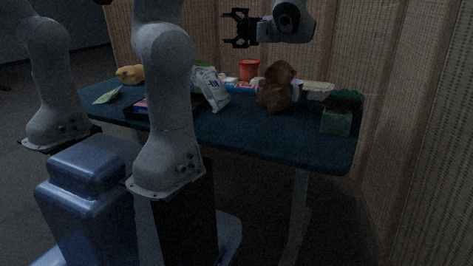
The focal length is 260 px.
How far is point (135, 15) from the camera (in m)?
0.59
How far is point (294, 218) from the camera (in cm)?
128.7
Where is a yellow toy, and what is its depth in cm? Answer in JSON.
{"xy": [133, 75], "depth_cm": 140.3}
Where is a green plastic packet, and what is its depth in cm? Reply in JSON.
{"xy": [109, 97], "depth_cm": 121.8}
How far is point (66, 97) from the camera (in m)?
0.89
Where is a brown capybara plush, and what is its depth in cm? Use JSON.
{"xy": [279, 89], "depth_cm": 102.0}
